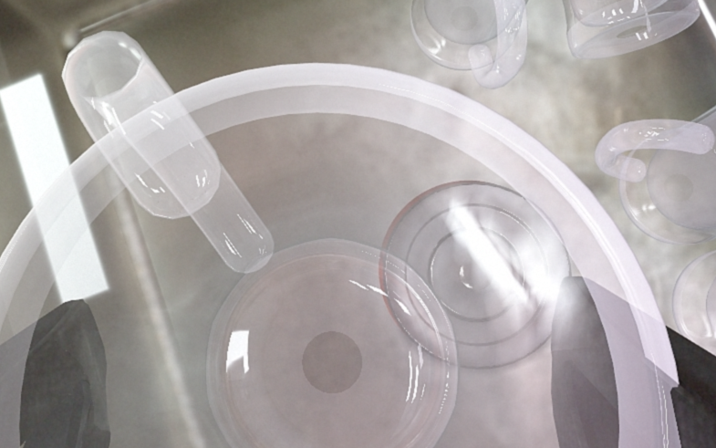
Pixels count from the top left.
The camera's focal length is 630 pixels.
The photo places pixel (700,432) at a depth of 6 cm.
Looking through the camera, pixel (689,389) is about 7 cm away.
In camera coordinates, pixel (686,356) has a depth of 7 cm.
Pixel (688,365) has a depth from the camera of 7 cm.
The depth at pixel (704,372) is 7 cm.
